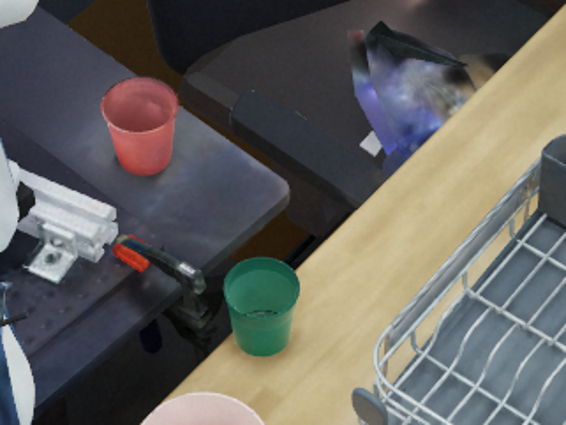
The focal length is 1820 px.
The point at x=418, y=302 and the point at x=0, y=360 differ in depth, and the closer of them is the point at x=0, y=360.
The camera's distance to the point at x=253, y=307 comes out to 6.1 ft.
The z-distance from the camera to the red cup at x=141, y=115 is 6.4 ft.
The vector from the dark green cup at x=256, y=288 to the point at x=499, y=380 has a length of 0.9 ft.
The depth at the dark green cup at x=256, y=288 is 6.0 ft.
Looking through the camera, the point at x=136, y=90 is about 6.3 ft away.
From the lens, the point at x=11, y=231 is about 5.9 ft away.
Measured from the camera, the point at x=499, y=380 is 5.8 ft away.
